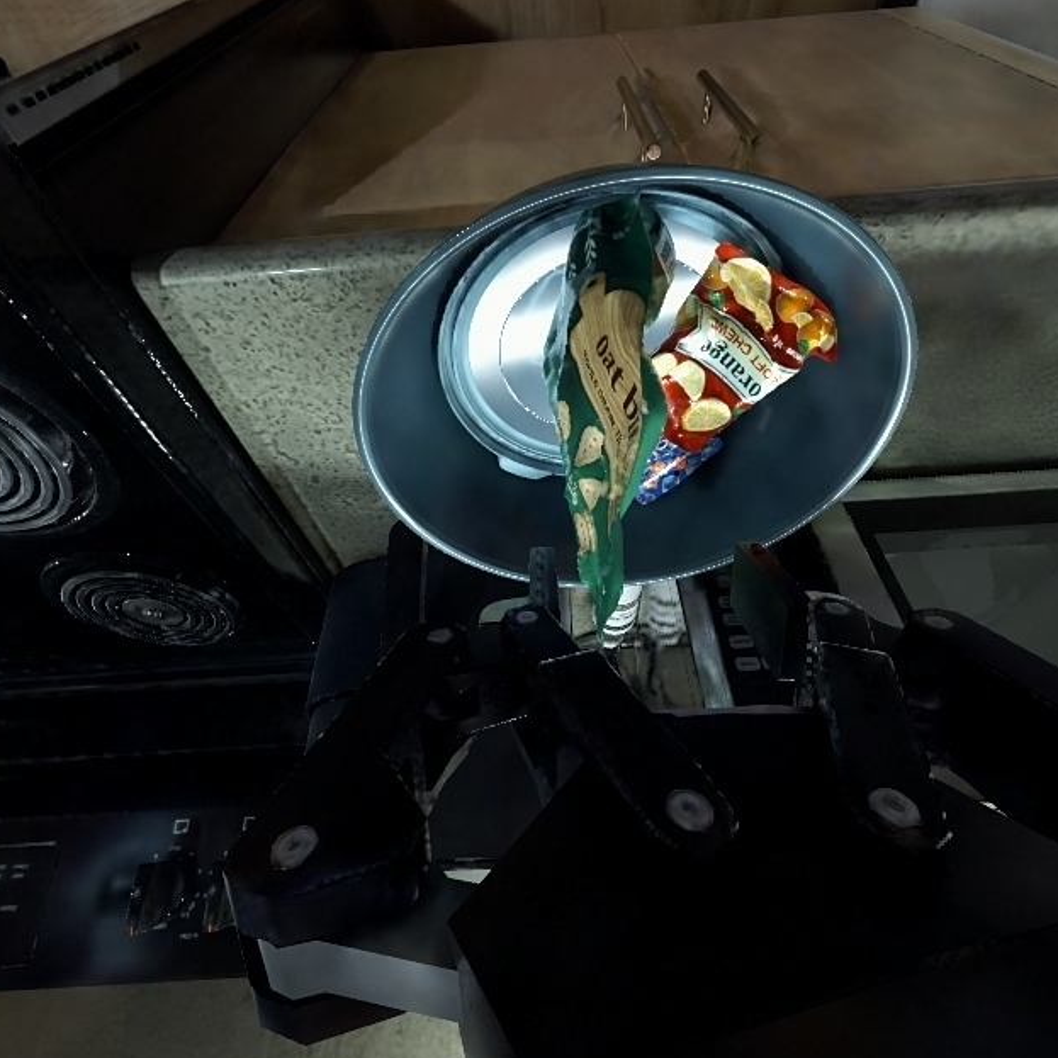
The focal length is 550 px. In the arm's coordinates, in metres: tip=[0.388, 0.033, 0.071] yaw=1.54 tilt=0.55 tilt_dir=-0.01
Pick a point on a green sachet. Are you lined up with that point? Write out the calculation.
Green sachet: pixel (598, 403)
Going straight down, the gripper lands at: (625, 482)
Offset right in the image ≈ -0.005 m
Offset up in the image ≈ -0.005 m, ignoring height (the point only appears above the landing spot because of the viewpoint)
Image right, in the arm's axes = (cos(yaw), sin(yaw)) = (cos(1.54), sin(1.54)) = (0.031, 1.000)
Image up, in the arm's axes = (-sin(yaw), cos(yaw)) = (-1.000, 0.031)
Move = offset right × image right + offset up × image up = -0.005 × (0.031, 1.000) + (-0.005) × (-1.000, 0.031) = (0.005, -0.005) m
Goal = tip + move = (0.388, 0.033) + (0.005, -0.005) = (0.393, 0.028) m
Distance to move = √(0.005² + (-0.005)²) = 0.007 m
Lined up (within 0.02 m)? 0.007 < 0.02, so yes
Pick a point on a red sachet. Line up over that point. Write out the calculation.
Red sachet: pixel (732, 315)
Going straight down, the gripper lands at: (625, 482)
Offset right in the image ≈ 0.088 m
Offset up in the image ≈ -0.033 m, ignoring height (the point only appears above the landing spot because of the viewpoint)
Image right, in the arm's axes = (cos(yaw), sin(yaw)) = (cos(1.54), sin(1.54)) = (0.031, 1.000)
Image up, in the arm's axes = (-sin(yaw), cos(yaw)) = (-1.000, 0.031)
Move = offset right × image right + offset up × image up = 0.088 × (0.031, 1.000) + (-0.033) × (-1.000, 0.031) = (0.036, 0.087) m
Goal = tip + move = (0.388, 0.033) + (0.036, 0.087) = (0.424, 0.120) m
Distance to move = √(0.036² + 0.087²) = 0.094 m
Already lined up (within 0.02 m)? 0.094 ≥ 0.02, so no
